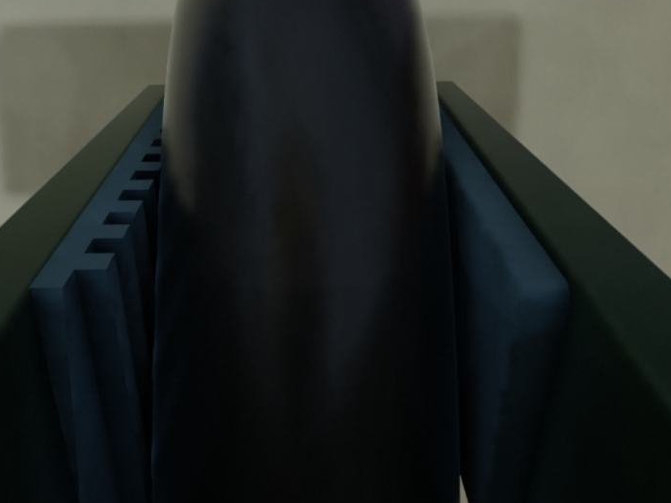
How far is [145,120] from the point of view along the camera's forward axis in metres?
0.063

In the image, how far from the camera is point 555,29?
20.6cm

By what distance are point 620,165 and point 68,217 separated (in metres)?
0.217

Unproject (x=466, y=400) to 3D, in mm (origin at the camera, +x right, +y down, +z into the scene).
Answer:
(10, 12, 51)

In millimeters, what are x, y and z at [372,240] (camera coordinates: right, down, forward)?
(3, -1, 44)

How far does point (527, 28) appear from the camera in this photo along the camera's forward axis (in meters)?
0.204

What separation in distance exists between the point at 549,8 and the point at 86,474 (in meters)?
0.208

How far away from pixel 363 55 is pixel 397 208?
1.2 cm

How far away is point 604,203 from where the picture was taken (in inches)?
8.84

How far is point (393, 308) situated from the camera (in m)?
0.044

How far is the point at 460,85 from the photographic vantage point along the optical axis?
206mm

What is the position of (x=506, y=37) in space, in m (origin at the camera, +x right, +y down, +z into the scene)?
(0.057, -0.072, 0.204)

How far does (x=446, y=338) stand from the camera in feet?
0.159

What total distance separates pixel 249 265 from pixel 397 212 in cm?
1.2

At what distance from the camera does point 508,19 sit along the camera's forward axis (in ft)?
0.664

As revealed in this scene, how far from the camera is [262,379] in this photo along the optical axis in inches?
1.64

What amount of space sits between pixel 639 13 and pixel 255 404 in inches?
8.59

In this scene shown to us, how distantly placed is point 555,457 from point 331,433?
0.014m
